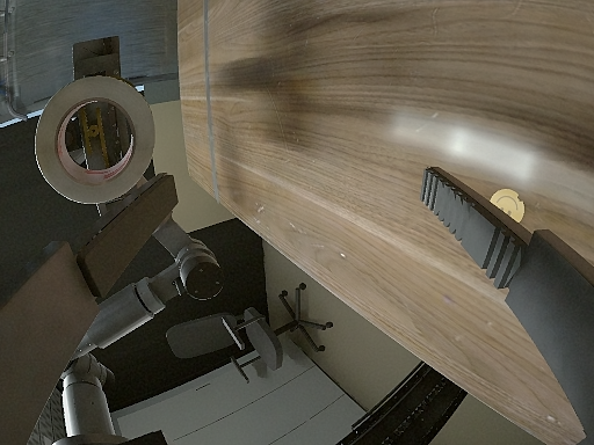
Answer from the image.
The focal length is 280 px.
* **depth of the spot at pixel <244, 49>:** 34 cm
* **depth of the spot at pixel <133, 225>:** 7 cm
* **depth of the white roll @ <135, 102>:** 12 cm
* **depth of the spot at pixel <214, 27>:** 39 cm
* **depth of the spot at pixel <486, 303>:** 18 cm
* **depth of the spot at pixel <349, 436>:** 44 cm
